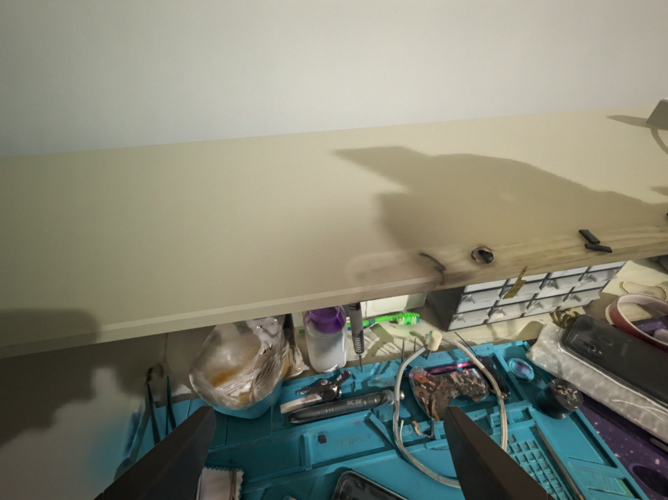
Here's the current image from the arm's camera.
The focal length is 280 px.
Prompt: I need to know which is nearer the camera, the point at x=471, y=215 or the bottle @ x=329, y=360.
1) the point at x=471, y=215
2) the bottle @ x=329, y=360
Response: 1)

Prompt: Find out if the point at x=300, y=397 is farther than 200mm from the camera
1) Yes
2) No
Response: 1)

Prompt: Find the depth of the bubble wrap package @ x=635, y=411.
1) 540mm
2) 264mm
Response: 2)

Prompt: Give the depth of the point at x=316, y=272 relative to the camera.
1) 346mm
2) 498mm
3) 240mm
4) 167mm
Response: 4)

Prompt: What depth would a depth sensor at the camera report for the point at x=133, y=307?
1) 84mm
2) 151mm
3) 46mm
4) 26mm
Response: 2)

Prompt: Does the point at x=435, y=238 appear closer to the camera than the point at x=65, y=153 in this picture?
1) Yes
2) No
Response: 1)

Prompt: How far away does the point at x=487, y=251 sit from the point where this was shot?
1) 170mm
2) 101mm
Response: 1)

